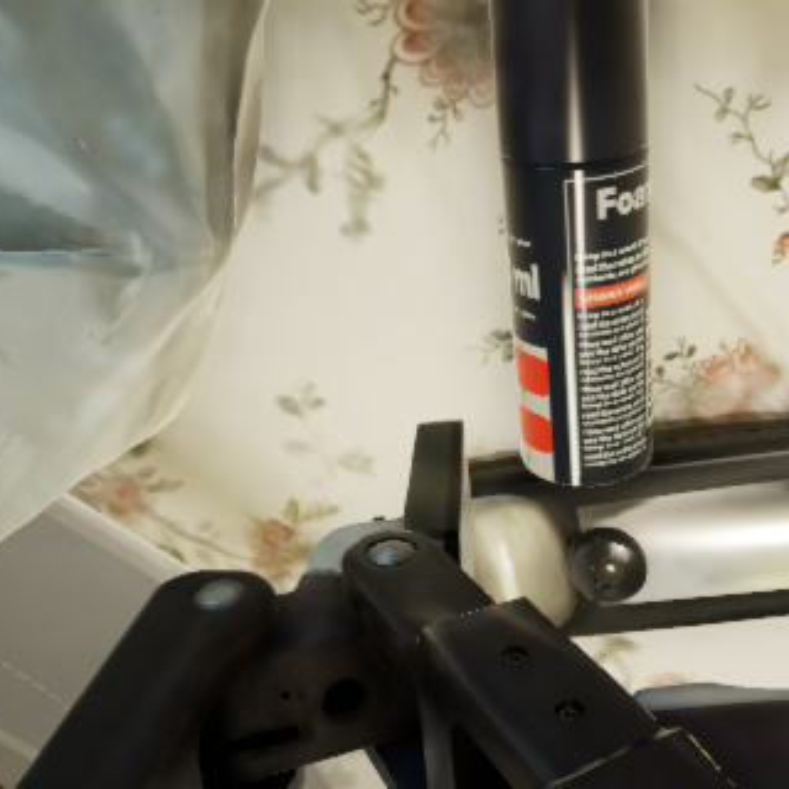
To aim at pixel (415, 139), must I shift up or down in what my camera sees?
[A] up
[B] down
A
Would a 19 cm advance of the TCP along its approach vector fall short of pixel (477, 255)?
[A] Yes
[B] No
B
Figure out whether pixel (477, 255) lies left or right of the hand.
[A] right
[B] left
B
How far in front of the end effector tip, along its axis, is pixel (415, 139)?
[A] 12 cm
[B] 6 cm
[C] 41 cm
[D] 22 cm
A
